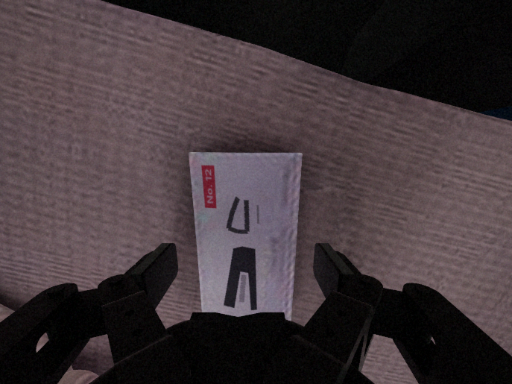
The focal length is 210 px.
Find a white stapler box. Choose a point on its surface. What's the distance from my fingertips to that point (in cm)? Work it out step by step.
Where the fingertips would meet: at (245, 253), depth: about 13.6 cm
White stapler box: at (239, 249), depth: about 13.1 cm
Ahead = object depth - fingertip depth = 13.1 - 13.6 = -0.5 cm
Right of the fingertips: about -0.4 cm
Down from the fingertips: about -0.3 cm
Total distance = sqrt(ahead^2 + right^2 + down^2) = sqrt((-0.5)^2 + (-0.4)^2 + (-0.3)^2) = 0.7 cm
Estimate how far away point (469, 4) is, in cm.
15.7
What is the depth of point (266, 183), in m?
0.119
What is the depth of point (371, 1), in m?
0.570
